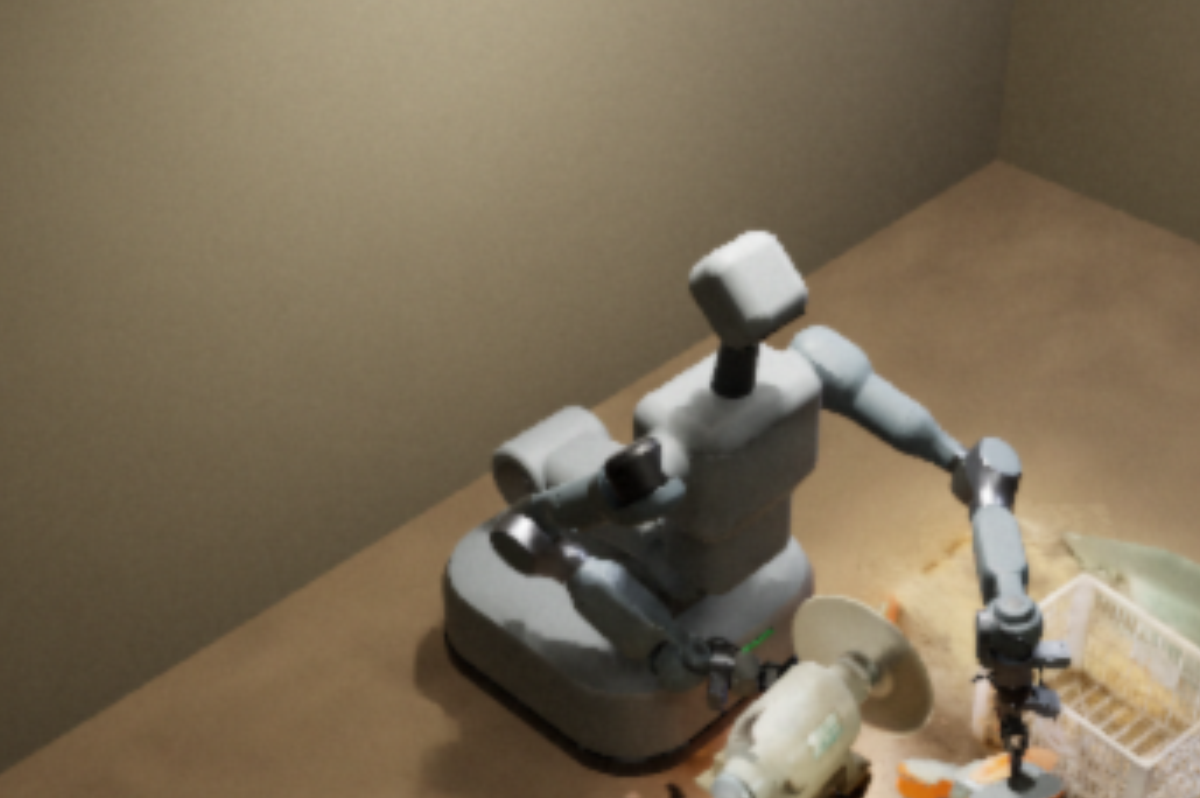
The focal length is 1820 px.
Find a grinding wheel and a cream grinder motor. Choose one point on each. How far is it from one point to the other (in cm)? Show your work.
Grinding wheel: pixel (893, 708), depth ~ 292.5 cm
Cream grinder motor: pixel (799, 747), depth ~ 272.9 cm
Difference in the image plane ~ 15.4 cm
Depth difference = 292.5 - 272.9 = 19.6 cm
Distance = sqrt(difference in the image plane**2 + depth difference**2) = sqrt(15.4**2 + 19.6**2) = 24.9 cm
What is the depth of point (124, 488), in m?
3.259
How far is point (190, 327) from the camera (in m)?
3.226
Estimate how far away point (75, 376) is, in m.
3.078
